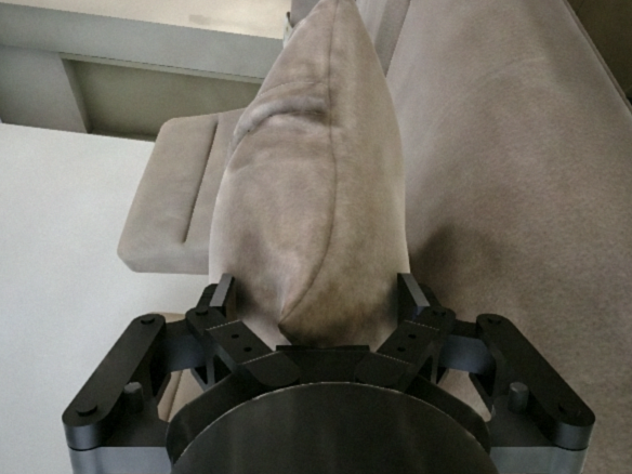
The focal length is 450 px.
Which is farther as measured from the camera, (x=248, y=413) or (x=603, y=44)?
(x=603, y=44)

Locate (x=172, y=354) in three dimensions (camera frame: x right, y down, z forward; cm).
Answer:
(-5.2, 4.2, 16.1)

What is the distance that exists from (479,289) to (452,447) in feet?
0.819

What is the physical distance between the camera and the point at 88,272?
1631mm

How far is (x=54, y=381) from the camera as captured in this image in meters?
1.388

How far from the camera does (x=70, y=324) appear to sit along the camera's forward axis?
4.939 feet

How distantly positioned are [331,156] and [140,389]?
135mm

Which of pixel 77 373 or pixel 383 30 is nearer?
pixel 383 30

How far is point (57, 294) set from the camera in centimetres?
156.3

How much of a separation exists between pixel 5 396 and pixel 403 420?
1.649 m

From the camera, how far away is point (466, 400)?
0.966 ft

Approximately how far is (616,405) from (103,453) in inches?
9.03

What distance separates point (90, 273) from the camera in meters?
1.630

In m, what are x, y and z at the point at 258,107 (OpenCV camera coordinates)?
(-0.032, -0.071, 0.249)

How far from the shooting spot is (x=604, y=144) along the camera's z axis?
12.66 inches

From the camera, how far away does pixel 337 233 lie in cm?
17.8

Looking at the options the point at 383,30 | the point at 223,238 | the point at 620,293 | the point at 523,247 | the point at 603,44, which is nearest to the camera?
the point at 223,238

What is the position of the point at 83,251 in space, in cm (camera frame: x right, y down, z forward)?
(-87.5, 5.5, 168.1)

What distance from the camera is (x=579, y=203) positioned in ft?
0.963

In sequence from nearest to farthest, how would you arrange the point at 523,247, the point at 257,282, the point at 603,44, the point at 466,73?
the point at 257,282 < the point at 523,247 < the point at 466,73 < the point at 603,44

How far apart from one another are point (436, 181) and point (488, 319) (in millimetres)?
270

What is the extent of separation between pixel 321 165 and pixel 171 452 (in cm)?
13.4

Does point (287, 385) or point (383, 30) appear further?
point (383, 30)
